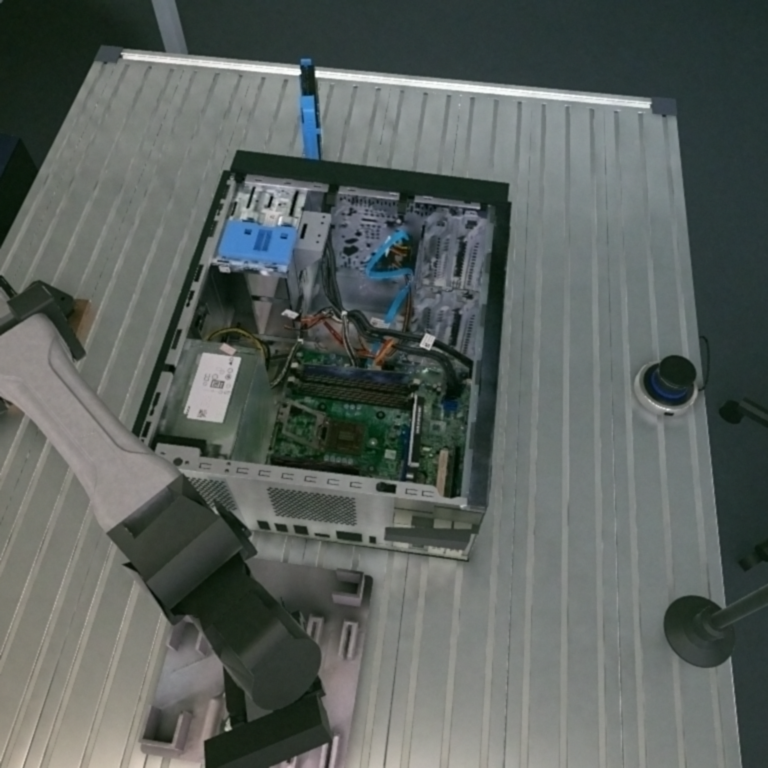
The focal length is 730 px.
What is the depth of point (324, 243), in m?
0.878
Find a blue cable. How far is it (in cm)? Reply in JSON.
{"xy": [404, 237], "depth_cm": 82.1}
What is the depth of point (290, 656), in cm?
50.9
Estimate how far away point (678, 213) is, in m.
1.116
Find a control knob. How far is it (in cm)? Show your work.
Pixel: (676, 382)
Edge pixels: (638, 398), (695, 377)
Size in the image = sqrt((695 - 638)**2 + (398 - 377)**2) = 61 px
Actual size ~ 7.4 cm
Distance = focal length * actual size / size in the image = 730 * 7.4 / 61 = 88.6 cm
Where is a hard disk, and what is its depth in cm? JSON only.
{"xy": [306, 89], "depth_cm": 102.6}
